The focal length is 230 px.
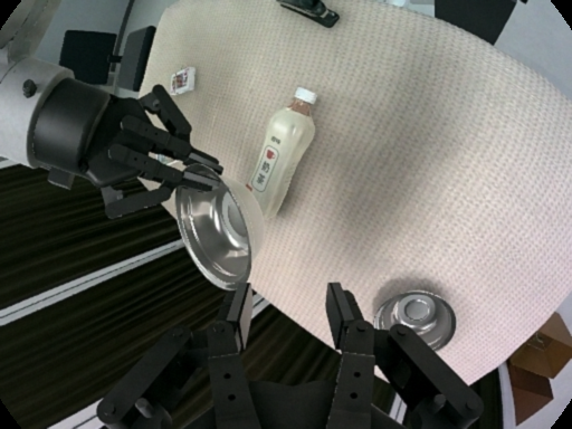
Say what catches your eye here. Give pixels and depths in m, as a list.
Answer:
- beige bottle (277,170): 0.336 m

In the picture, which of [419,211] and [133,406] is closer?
[133,406]

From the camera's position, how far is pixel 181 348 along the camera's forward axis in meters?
0.079

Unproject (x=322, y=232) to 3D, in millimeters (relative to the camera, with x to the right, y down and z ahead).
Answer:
(60, 30, 382)

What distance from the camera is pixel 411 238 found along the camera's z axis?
0.998ft

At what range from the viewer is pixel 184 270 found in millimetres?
920

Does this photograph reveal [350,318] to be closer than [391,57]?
Yes

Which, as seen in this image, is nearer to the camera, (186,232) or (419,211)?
(186,232)

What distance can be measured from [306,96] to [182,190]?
0.205 m

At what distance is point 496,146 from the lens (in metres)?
0.208

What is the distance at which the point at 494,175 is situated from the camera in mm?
219

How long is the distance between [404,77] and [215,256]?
0.339 meters

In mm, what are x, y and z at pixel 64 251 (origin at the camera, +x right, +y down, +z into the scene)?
(-953, 161, 678)

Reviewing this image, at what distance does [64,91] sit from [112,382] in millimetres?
610

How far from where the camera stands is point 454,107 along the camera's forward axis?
229 millimetres

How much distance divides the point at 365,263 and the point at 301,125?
0.754 ft

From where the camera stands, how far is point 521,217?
0.671ft

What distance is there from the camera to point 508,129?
19.1 cm
